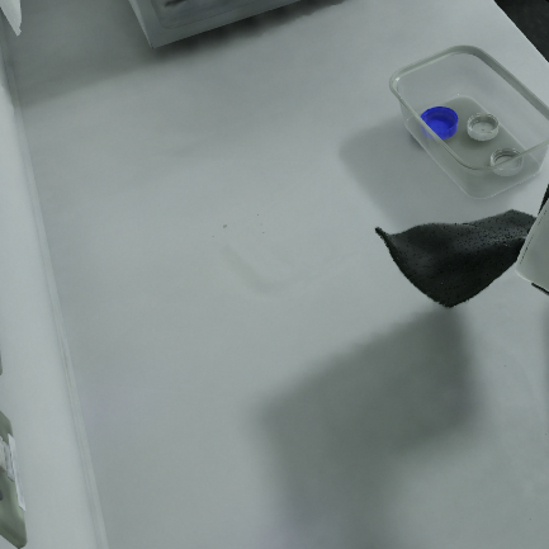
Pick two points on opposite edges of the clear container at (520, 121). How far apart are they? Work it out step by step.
Real size ≈ 11.4 cm
Opposite edges: (432, 157), (513, 76)
Size in pixels = √((513 − 432)² + (157 − 76)²) = 115 px
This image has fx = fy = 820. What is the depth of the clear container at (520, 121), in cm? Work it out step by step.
Distance = focal length × real size / size in pixels = 820 × 11.4 / 115 = 81.3 cm
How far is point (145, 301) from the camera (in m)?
0.769
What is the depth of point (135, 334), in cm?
74.7
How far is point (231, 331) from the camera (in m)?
0.738
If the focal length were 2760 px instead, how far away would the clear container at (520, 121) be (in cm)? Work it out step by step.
Distance = focal length × real size / size in pixels = 2760 × 11.4 / 115 = 273.6 cm
